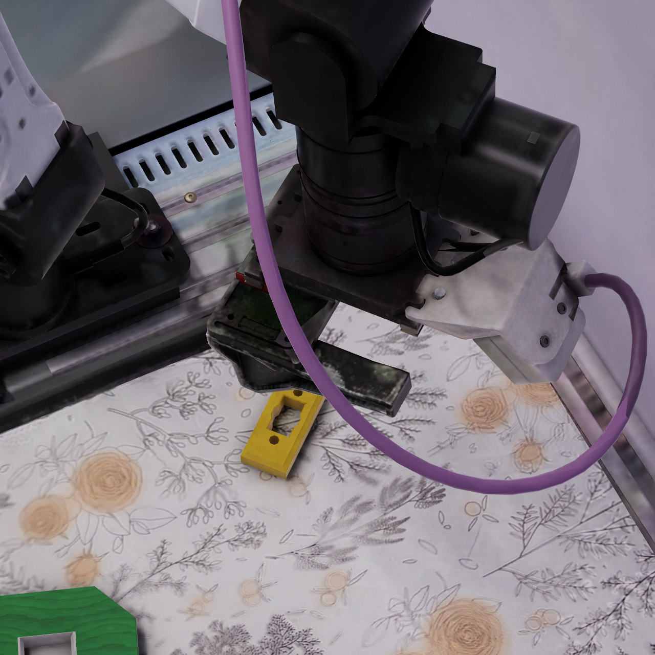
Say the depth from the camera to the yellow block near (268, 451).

1173mm.

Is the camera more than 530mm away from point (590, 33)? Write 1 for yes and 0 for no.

1

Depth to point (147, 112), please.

1305mm.

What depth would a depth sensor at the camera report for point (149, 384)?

1209mm.

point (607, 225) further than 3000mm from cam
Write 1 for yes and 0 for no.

0

